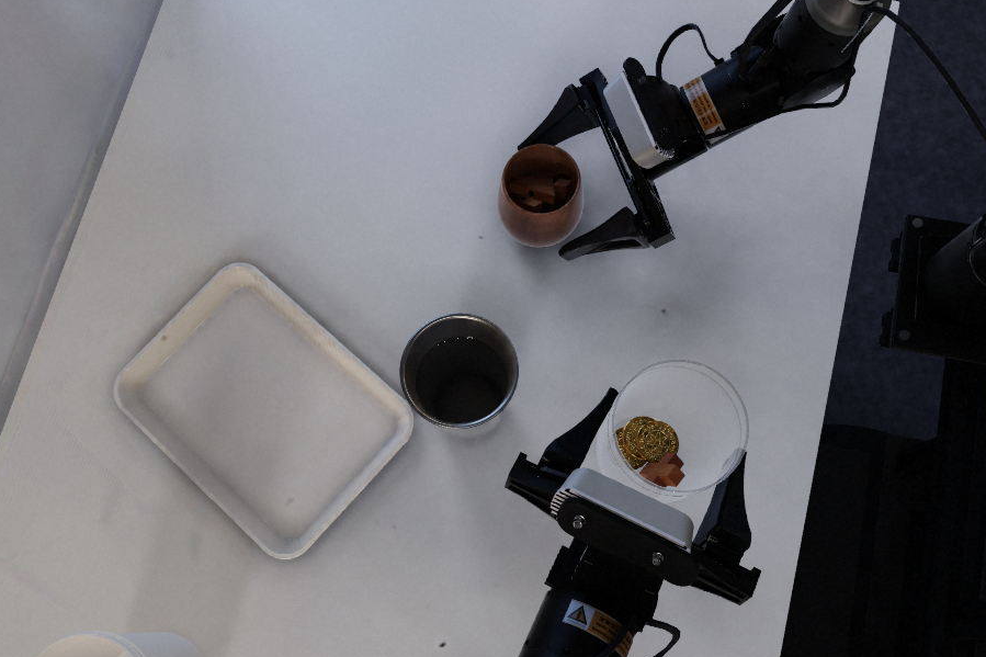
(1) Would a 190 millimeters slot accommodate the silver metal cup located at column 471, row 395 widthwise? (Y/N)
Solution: Y
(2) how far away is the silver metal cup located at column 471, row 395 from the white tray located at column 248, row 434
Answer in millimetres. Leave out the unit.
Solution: 222
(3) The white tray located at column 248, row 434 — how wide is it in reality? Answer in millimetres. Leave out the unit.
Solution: 238
